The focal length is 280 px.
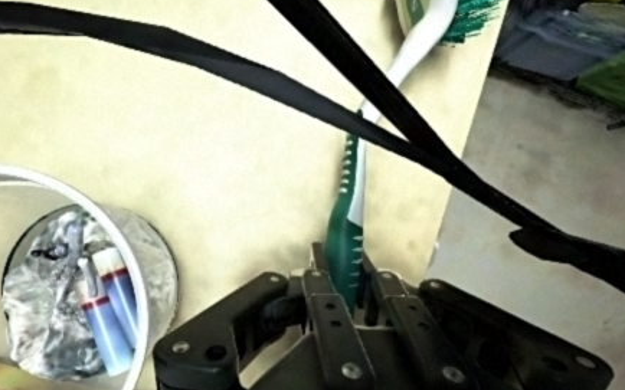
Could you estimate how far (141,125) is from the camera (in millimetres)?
169

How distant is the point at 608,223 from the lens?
1.222 meters

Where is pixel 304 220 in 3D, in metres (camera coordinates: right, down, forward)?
(-0.007, 0.017, 0.172)

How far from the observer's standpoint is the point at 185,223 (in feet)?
0.537

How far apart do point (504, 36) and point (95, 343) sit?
4.210ft

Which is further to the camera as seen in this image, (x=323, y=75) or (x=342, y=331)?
(x=323, y=75)

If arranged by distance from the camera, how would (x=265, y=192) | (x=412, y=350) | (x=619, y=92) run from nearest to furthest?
(x=412, y=350), (x=265, y=192), (x=619, y=92)

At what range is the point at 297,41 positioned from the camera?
7.31 inches

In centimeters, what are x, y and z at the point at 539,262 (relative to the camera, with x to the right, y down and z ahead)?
(88.8, 28.2, 116.8)

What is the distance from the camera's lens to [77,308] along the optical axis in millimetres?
125

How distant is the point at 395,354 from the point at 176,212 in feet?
0.461

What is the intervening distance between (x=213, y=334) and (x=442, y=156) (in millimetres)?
76

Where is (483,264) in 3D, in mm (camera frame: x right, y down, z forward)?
(660, 284, 1142)

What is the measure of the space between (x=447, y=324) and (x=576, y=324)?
4.925 feet

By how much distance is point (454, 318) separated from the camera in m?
0.117

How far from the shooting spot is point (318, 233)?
0.564ft

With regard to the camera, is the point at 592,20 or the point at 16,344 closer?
the point at 16,344

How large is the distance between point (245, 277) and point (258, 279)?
5.8cm

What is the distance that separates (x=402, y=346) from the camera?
0.085 metres

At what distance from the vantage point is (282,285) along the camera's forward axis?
10.9 cm

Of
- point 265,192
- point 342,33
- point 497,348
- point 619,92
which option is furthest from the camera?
point 619,92

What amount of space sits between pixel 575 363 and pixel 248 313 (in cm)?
9.9

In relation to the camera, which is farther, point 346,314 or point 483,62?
point 483,62
